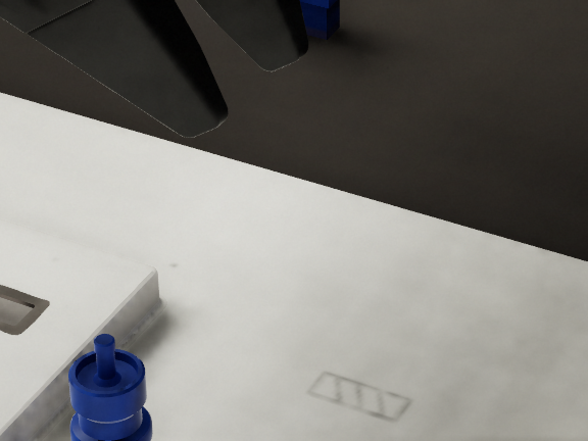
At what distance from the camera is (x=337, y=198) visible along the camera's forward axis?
1.635 ft

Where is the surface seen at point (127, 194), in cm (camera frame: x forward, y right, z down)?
(50.1, -3.5, -0.6)

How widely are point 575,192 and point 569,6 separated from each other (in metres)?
0.079

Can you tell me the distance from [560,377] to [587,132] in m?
0.095

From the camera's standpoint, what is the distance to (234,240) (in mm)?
487

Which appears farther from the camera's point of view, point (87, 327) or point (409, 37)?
point (409, 37)

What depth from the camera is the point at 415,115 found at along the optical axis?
0.535 meters

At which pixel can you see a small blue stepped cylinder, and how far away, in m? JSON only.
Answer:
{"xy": [99, 409], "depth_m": 0.408}

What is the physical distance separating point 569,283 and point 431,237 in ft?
0.103

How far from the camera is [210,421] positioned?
44.0 cm

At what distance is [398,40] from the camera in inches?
22.12

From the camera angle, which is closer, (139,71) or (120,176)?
(139,71)

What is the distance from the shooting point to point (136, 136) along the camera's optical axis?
1.703ft

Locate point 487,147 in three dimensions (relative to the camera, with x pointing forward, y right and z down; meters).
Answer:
(0.524, 0.043, -0.016)

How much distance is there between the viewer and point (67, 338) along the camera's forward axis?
1.469 ft

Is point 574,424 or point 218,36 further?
point 218,36

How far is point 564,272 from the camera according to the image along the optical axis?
47.6cm

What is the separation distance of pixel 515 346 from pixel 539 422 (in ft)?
0.074
